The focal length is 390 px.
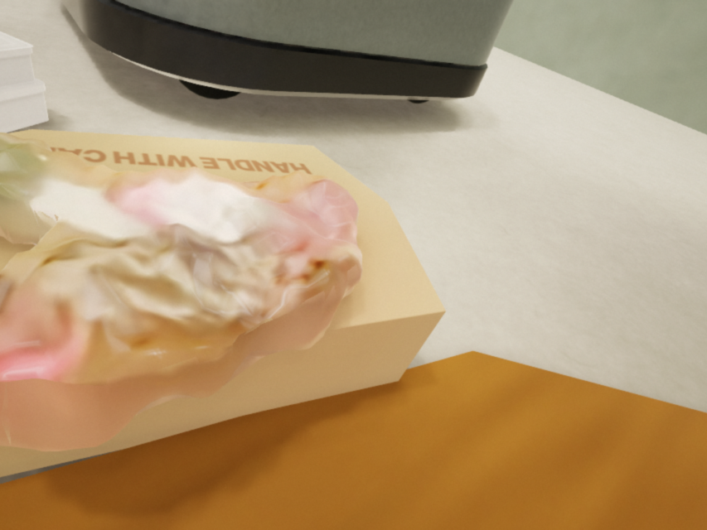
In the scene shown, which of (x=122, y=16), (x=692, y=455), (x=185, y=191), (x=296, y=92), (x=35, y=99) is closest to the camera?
(x=185, y=191)

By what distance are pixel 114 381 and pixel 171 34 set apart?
362 millimetres

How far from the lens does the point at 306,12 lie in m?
0.378

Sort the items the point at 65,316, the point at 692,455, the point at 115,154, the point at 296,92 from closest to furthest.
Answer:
1. the point at 65,316
2. the point at 115,154
3. the point at 692,455
4. the point at 296,92

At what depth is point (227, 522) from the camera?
14.6cm

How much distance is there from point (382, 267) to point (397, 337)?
0.036m

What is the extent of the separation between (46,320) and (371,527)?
14.2cm

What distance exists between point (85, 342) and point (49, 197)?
73mm

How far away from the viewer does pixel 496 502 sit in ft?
0.602

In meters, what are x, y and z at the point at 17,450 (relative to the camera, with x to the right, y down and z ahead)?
(-0.121, 0.067, 0.133)

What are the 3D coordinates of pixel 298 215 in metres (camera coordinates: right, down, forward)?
(-0.025, -0.022, 0.176)

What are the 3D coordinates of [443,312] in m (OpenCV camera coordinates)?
(0.041, 0.022, 0.183)

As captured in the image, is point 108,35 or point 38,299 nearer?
point 38,299

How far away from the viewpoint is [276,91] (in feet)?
1.341

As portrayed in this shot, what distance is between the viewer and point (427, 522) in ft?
0.551

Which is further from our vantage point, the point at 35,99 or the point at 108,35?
the point at 108,35

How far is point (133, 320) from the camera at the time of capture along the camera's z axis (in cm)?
10.7

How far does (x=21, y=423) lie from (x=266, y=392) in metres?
0.092

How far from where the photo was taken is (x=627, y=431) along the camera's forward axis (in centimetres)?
23.9

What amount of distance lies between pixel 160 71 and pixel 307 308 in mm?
355

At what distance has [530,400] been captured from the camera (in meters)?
0.237

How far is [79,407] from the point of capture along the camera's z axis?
98 millimetres

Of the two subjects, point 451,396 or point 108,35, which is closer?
point 451,396
